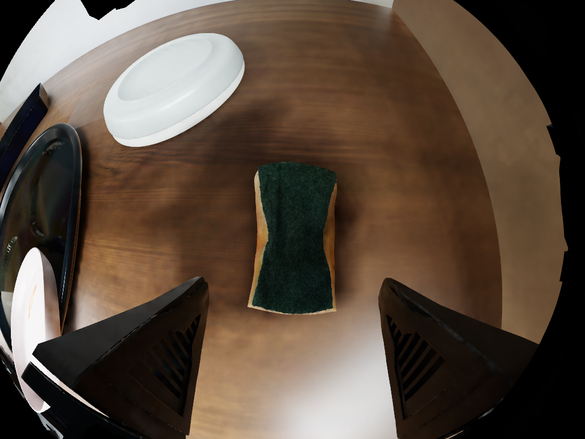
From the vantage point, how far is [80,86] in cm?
23.6

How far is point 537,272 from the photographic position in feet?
0.321

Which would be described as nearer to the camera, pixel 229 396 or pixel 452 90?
pixel 229 396

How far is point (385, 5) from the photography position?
28.2 centimetres

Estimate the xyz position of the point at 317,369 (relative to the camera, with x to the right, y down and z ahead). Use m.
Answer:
(0.018, 0.105, 0.131)

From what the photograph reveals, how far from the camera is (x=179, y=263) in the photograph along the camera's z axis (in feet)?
0.496

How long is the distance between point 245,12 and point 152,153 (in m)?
0.312

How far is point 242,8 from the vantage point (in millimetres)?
269

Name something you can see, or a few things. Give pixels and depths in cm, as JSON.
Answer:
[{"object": "light blue white plate", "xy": [186, 73], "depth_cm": 16.8}]

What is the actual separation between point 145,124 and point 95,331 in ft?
0.614

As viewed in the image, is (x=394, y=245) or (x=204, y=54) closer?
(x=394, y=245)

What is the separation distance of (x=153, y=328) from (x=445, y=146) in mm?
259

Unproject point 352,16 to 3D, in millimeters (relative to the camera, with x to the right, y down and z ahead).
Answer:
(101, -345, 257)

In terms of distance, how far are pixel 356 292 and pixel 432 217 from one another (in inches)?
3.54

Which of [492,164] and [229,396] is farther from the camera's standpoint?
[492,164]

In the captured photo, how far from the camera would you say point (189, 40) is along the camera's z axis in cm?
19.6

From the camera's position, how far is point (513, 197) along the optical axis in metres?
0.131

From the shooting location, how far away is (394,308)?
78 mm
